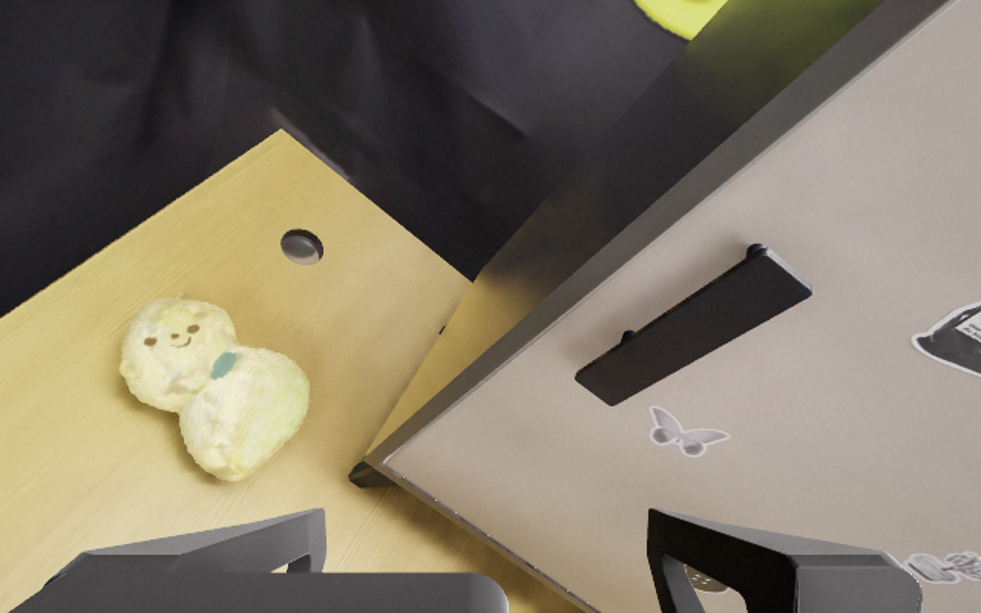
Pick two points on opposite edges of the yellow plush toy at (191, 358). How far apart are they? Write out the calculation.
Physical size ≈ 20.1 cm
Edge pixels: (141, 308), (280, 447)
Size in pixels = √((280 - 141)² + (447 - 308)²) = 197 px
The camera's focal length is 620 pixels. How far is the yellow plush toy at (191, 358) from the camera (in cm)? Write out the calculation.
Depth = focal length × physical size / size in pixels = 620 × 20.1 / 197 = 63.3 cm
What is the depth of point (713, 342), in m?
0.306
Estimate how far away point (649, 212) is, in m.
0.309
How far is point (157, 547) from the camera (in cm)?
10.5
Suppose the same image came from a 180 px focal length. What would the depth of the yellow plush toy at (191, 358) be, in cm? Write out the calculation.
Depth = focal length × physical size / size in pixels = 180 × 20.1 / 197 = 18.4 cm
